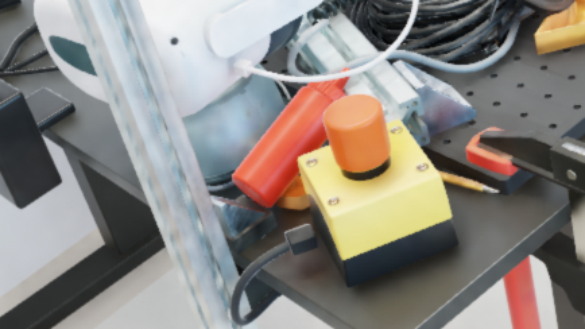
<question>The yellow emergency stop box located at (368, 219) — depth?
[A] 28.8 inches
[B] 60.2 inches
[C] 13.8 inches</question>
<answer>[A] 28.8 inches</answer>
<question>How far away does the orange wedge located at (565, 31) sit from the point where this was shot?
[A] 72.9 inches
[B] 327.0 inches
[C] 34.4 inches
[D] 154.4 inches</question>
<answer>[C] 34.4 inches</answer>
<question>Pick the farther one: the point at (302, 232) or the point at (391, 41).
[A] the point at (302, 232)
[B] the point at (391, 41)</question>
<answer>[B] the point at (391, 41)</answer>
<question>I want to know how far the point at (100, 131) is from the camera.
[A] 21.8 inches
[B] 38.4 inches
[C] 67.8 inches</question>
<answer>[B] 38.4 inches</answer>
<question>What's the depth to the point at (572, 38)?
[A] 34.5 inches
[B] 57.4 inches</question>
<answer>[A] 34.5 inches</answer>
<question>What distance is the point at (268, 122) from the camera at?
[A] 35.1 inches
[B] 18.9 inches</question>
<answer>[A] 35.1 inches</answer>
<question>Estimate depth: the point at (472, 139).
[A] 9.4 inches
[B] 17.3 inches
[C] 31.8 inches
[D] 5.1 inches</question>
<answer>[C] 31.8 inches</answer>
<question>20 inches: is the point at (325, 101) farther than that from the camera?
[A] Yes
[B] No</question>
<answer>[A] Yes</answer>
